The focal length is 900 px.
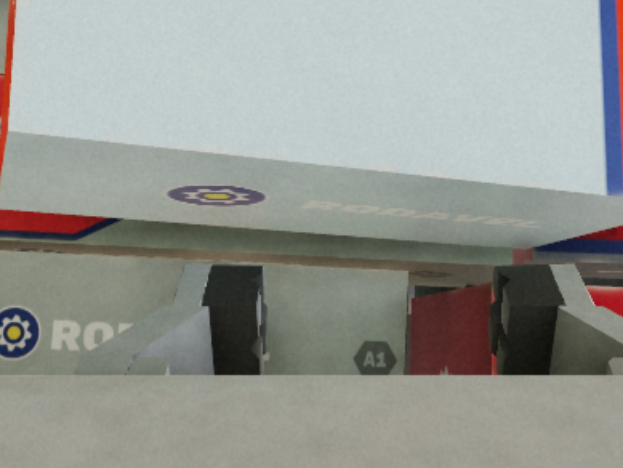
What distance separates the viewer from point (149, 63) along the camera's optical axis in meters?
0.134

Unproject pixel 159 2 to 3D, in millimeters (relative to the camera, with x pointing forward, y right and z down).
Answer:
(136, -23, -35)

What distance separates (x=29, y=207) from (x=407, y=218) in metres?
0.075

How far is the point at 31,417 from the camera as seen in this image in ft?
0.370

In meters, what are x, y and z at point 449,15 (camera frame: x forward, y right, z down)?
(0.154, 0.024, -0.037)

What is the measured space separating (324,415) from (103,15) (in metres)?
0.067

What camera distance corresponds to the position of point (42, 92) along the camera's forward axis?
12.8cm

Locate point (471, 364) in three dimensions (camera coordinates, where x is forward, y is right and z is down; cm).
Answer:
(20.1, 3.6, 2.9)

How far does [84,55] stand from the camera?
131 millimetres

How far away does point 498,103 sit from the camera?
6.10 inches

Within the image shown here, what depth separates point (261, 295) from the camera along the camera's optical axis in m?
0.164

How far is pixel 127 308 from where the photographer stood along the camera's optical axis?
219 mm

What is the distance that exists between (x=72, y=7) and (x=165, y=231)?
98 millimetres

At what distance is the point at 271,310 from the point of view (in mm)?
218

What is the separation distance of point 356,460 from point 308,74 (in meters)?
0.065

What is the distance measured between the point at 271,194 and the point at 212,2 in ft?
0.125

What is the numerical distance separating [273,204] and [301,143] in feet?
0.107

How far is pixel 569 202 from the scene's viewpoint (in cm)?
16.7
